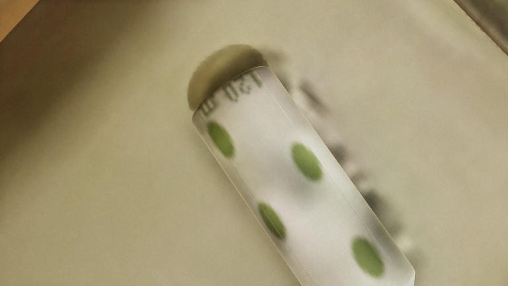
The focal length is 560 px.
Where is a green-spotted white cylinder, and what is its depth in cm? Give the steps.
Position in the image: (286, 185)
Opposite edges: (261, 225), (341, 168)
Size in pixels = √((341 - 261)² + (225 - 168)²) = 98 px
Actual size ≈ 3.6 cm
Distance from the camera = focal length × actual size / size in pixels = 560 × 3.6 / 98 = 20.6 cm
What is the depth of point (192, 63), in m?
0.236
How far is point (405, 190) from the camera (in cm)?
22.4
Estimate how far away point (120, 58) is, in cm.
23.9
